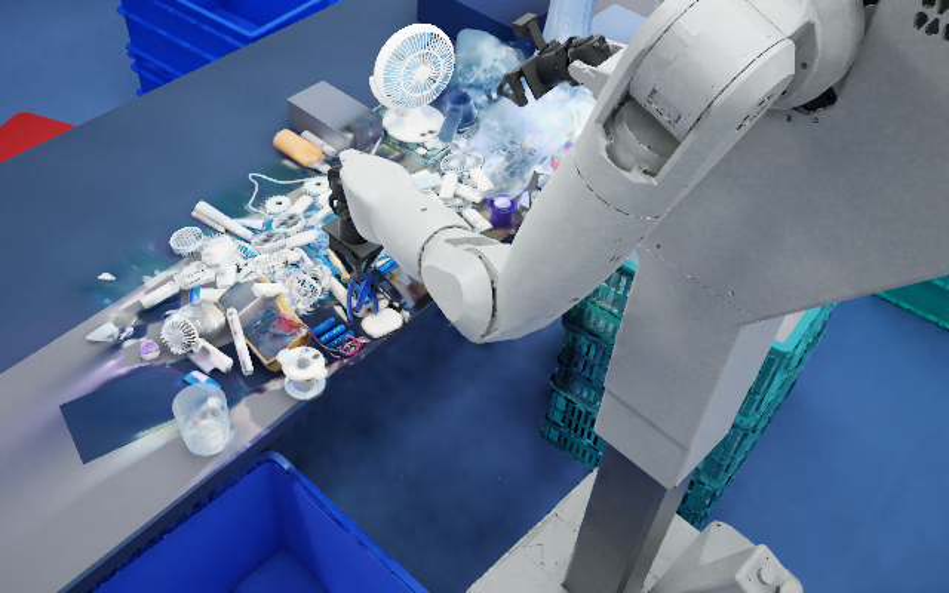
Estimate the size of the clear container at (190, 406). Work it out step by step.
Physical size ≈ 11.3 cm
Edge pixels: (194, 384), (212, 454)
Apparent size = √((212 - 194)² + (454 - 384)²) = 72 px
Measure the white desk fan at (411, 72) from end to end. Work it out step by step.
Physical size ≈ 25.2 cm
Edge pixels: (399, 140), (420, 24)
Apparent size = √((420 - 399)² + (140 - 24)²) = 118 px
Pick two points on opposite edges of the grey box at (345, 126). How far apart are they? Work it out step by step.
Physical size ≈ 20.7 cm
Edge pixels: (293, 96), (375, 144)
Apparent size = √((375 - 293)² + (144 - 96)²) = 95 px
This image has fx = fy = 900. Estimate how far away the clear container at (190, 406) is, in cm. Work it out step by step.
Distance from the camera = focal length × physical size / apparent size = 900 × 11.3 / 72 = 141.2 cm
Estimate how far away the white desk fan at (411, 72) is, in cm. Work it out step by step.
Distance from the camera = focal length × physical size / apparent size = 900 × 25.2 / 118 = 192.2 cm
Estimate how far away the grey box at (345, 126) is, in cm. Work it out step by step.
Distance from the camera = focal length × physical size / apparent size = 900 × 20.7 / 95 = 196.1 cm
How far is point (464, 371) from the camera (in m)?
2.520
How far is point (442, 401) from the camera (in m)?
2.445
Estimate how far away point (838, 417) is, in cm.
249.9
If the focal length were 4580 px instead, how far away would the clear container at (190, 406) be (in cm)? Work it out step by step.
Distance from the camera = focal length × physical size / apparent size = 4580 × 11.3 / 72 = 718.8 cm
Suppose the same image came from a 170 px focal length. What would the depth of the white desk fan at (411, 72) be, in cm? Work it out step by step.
Distance from the camera = focal length × physical size / apparent size = 170 × 25.2 / 118 = 36.3 cm
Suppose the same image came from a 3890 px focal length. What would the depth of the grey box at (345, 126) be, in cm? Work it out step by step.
Distance from the camera = focal length × physical size / apparent size = 3890 × 20.7 / 95 = 847.6 cm
